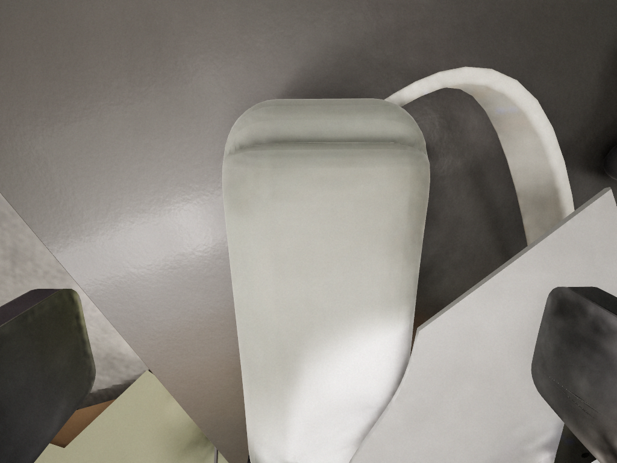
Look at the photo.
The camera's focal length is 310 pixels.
distance point x=522, y=198 to point x=614, y=240 (inches)	2.1
distance point x=438, y=25 to point x=613, y=93 (inches)	3.6
distance point x=337, y=335 to point x=21, y=102 (inches)	7.1
point x=614, y=240 depth value (inches)	3.5
sensor-to-point x=438, y=25 distance (inches)	5.5
depth reading for point x=613, y=93 (inches)	5.9
sensor-to-point x=522, y=198 distance (inches)	5.5
